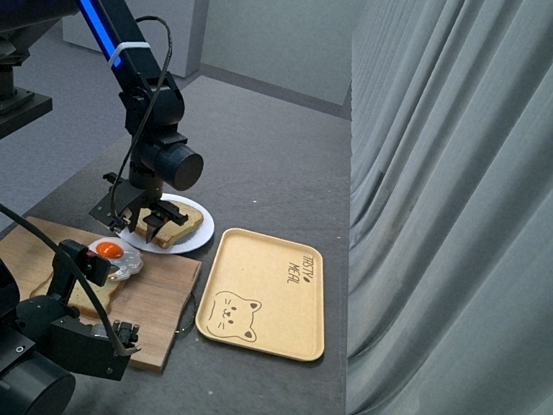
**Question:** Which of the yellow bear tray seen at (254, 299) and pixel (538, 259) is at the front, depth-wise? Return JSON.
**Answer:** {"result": "pixel (538, 259)"}

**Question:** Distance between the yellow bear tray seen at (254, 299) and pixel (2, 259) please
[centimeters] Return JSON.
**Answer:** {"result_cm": 42.2}

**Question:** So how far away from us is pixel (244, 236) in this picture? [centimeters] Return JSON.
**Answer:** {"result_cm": 88.9}

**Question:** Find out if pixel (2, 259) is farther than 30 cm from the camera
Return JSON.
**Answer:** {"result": true}

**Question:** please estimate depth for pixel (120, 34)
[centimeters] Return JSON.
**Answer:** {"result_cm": 57.7}

